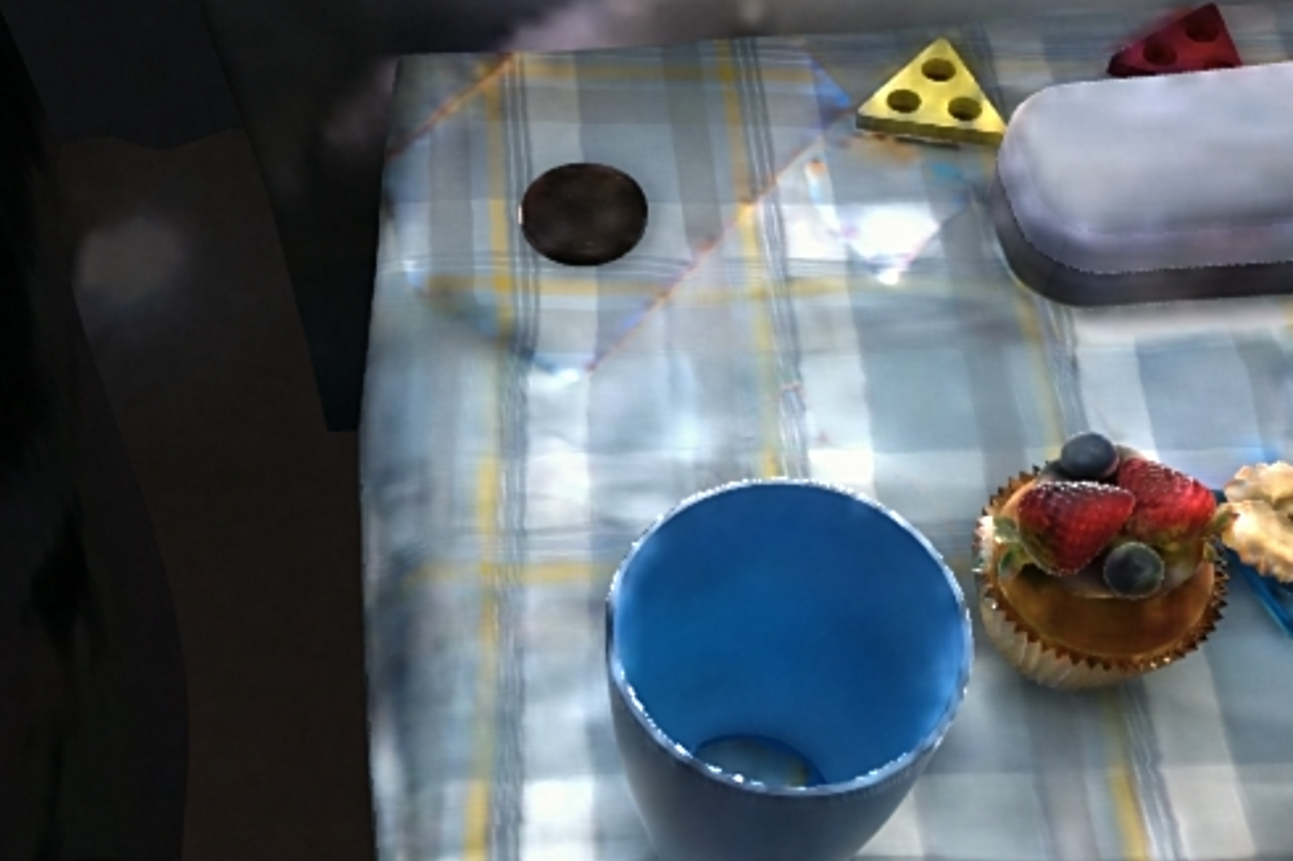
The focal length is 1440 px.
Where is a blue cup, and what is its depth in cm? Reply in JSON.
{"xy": [762, 585], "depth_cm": 35.3}
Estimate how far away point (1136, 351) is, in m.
0.47
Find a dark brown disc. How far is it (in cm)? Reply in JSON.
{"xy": [596, 222], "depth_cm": 49.6}
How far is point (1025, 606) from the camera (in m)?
0.38
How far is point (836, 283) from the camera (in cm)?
48.6
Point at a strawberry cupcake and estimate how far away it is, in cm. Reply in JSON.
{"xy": [1094, 520], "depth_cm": 35.7}
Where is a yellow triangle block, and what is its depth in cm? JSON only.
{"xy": [957, 96], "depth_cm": 52.1}
